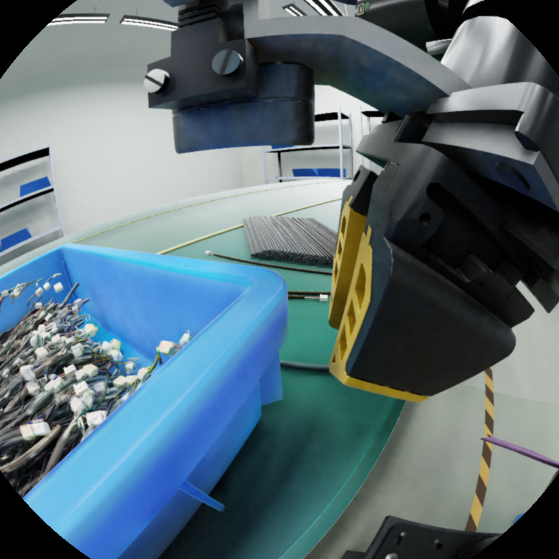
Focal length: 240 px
Query: Camera distance of the spot at column 425, row 194?
(a) 5.0 centimetres
(b) 3.4 centimetres
(c) 7.4 centimetres
(d) 2.3 centimetres
Result: b
Query: Which is farther out, the spot at column 426, row 494 or the spot at column 263, row 293?
(a) the spot at column 263, row 293
(b) the spot at column 426, row 494
Result: b
Query: What's the z-distance of the spot at column 332, row 392 from the camera?
(a) 12.0 centimetres
(b) 23.2 centimetres
Result: a
Query: How far does the spot at column 358, row 295 lie from the point of view of this shot?
(a) 6.4 centimetres
(b) 3.2 centimetres
(c) 12.8 centimetres
Result: a
Query: the depth at the spot at column 170, row 251?
(a) 36.8 centimetres
(b) 79.3 centimetres
Result: a
